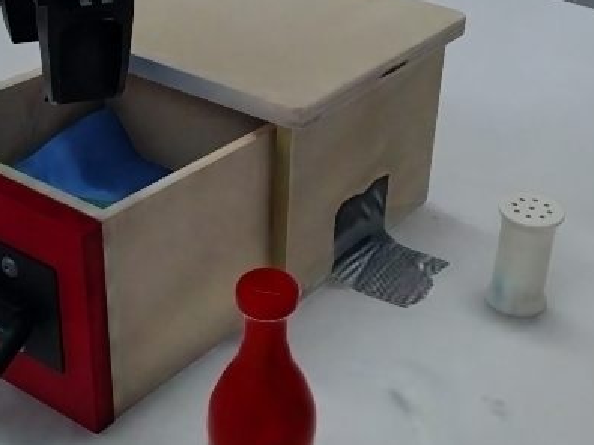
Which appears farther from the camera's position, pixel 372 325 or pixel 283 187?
pixel 372 325

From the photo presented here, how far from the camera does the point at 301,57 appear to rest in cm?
46.3

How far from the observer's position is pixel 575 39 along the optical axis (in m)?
0.801

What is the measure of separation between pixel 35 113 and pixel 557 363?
250 millimetres

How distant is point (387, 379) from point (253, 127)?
0.393 feet

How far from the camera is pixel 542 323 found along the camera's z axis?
482 millimetres

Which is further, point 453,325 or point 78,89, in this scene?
point 453,325

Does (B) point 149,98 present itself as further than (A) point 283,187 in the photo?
Yes

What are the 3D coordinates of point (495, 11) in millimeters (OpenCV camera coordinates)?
(156, -166, 846)

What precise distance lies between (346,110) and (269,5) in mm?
85

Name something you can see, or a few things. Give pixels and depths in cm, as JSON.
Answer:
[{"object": "wooden drawer box", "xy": [361, 127], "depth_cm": 48.1}, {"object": "red bottle", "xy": [251, 436], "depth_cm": 31.0}]

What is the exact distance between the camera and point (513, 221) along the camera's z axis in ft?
1.517

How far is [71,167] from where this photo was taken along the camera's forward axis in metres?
0.485

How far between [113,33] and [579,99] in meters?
0.431

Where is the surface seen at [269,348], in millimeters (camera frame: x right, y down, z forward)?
(-8, 35, 306)

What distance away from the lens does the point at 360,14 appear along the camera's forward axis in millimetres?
514

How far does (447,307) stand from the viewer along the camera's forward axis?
0.490 meters

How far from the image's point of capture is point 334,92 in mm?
434
